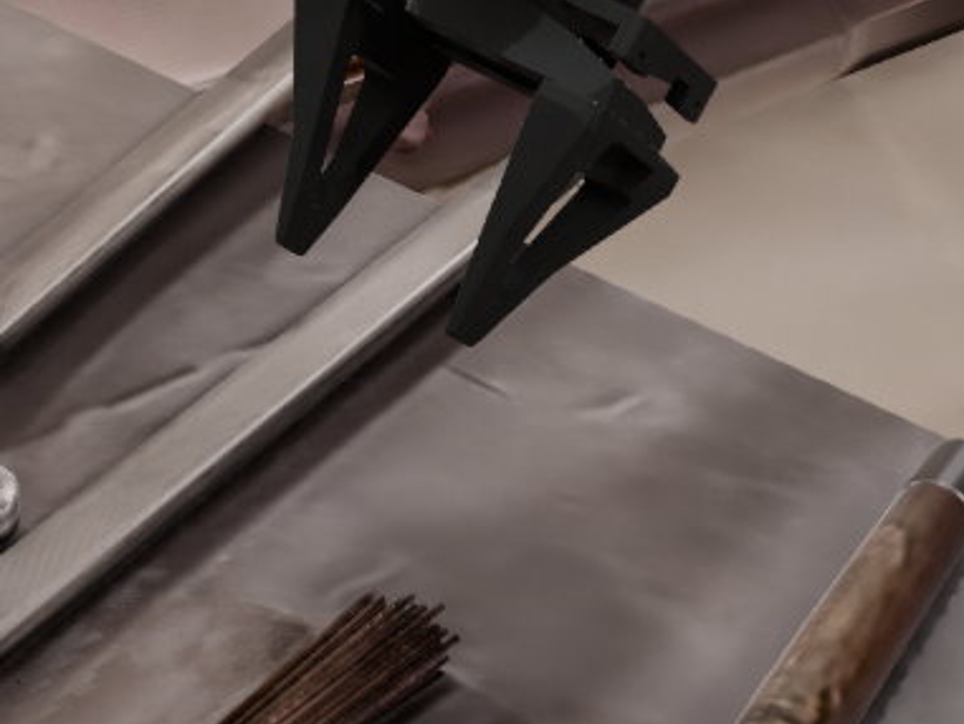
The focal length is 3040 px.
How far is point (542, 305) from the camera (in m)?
1.179
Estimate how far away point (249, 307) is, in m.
1.162
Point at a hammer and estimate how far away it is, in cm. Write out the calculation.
Pixel: (874, 629)
Edges: (825, 594), (905, 646)
Size in the image = sqrt((905 - 825)^2 + (646 - 594)^2) = 95 px
Actual size: about 3.0 cm
Distance = focal length * actual size / size in the image = 3040 * 3.0 / 95 = 96.0 cm
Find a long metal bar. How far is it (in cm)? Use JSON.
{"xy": [327, 345], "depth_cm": 111.6}
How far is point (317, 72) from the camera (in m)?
0.865
